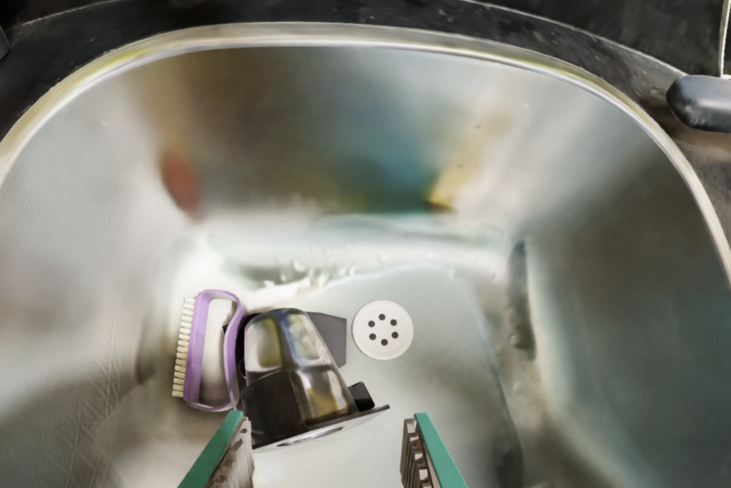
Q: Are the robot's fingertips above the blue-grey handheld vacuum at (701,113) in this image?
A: No.
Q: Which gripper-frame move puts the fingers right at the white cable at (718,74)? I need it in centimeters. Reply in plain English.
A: 31.3 cm to the right, 18.5 cm up and 5.9 cm forward in the gripper frame.
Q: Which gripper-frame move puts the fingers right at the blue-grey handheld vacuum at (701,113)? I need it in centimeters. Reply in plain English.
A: 25.4 cm to the right, 14.2 cm up and 5.2 cm forward in the gripper frame.
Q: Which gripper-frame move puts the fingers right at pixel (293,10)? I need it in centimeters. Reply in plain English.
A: 2.5 cm to the left, 19.6 cm up and 9.3 cm forward in the gripper frame.
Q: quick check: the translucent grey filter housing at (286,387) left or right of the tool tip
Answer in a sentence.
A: For the translucent grey filter housing at (286,387), it's left.
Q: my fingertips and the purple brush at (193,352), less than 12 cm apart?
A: No.
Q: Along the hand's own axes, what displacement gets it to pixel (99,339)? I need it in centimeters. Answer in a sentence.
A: The TCP reaches pixel (99,339) after a tool-frame translation of 16.3 cm to the left, 1.4 cm down and 9.9 cm forward.
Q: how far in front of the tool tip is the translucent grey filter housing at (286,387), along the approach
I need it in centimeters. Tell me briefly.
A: 9.6 cm from the fingertips.
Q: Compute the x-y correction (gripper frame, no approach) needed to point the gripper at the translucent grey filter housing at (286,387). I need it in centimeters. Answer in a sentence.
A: The sideways and vertical offset from the gripper's axis to the translucent grey filter housing at (286,387) is 2.9 cm to the left and 2.9 cm down.
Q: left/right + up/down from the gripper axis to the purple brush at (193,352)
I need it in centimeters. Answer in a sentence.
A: Aligning the claw with the purple brush at (193,352) in the tool frame takes 11.1 cm to the left and 3.5 cm down.
